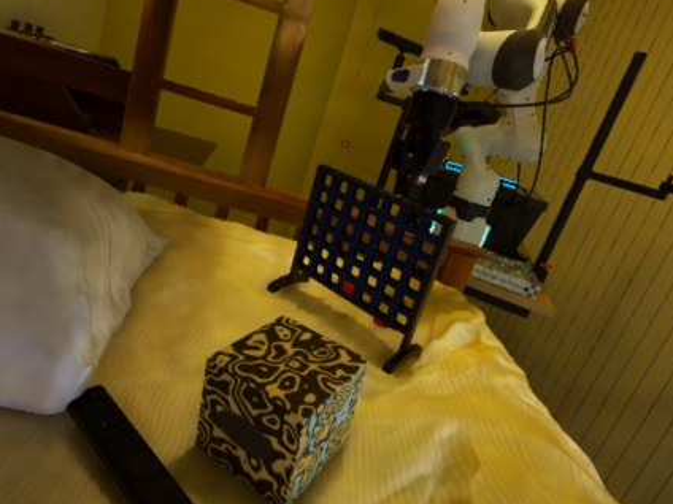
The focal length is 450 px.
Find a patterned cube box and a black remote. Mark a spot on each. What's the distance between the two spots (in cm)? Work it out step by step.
Patterned cube box: at (261, 401), depth: about 39.6 cm
Black remote: at (138, 487), depth: about 36.2 cm
Difference across the image: about 11.1 cm
Depth difference = 39.6 - 36.2 = 3.4 cm
Distance = sqrt(difference across the image^2 + depth difference^2) = sqrt(11.1^2 + 3.4^2) = 11.6 cm
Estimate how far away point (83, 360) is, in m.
0.41
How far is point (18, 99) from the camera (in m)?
1.44
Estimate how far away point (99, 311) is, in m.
0.53
